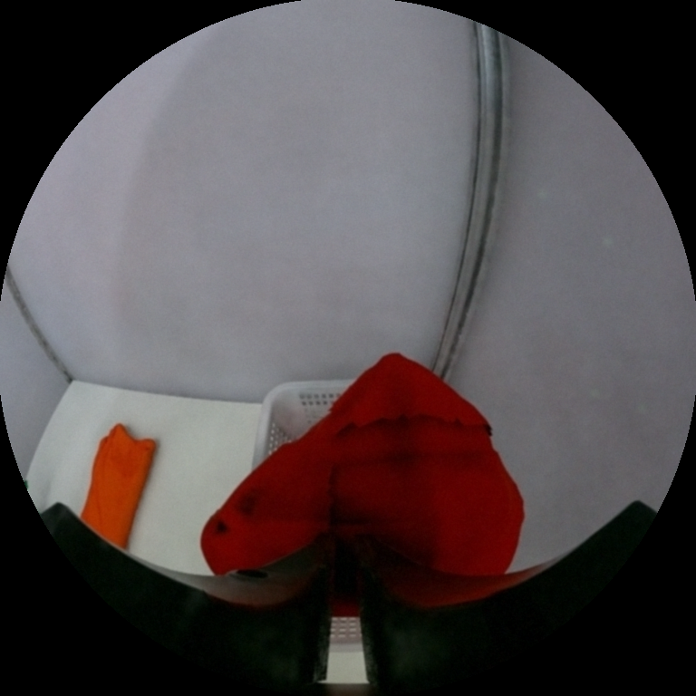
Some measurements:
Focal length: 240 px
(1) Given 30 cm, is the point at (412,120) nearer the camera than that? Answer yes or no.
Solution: yes
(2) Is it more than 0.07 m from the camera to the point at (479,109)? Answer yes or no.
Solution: yes
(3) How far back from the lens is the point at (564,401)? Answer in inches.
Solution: It's roughly 4.9 in from the lens.
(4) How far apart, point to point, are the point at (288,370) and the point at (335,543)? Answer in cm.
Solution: Around 34.1 cm.
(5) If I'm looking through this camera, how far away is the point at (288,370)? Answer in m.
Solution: I'd say 0.397 m.
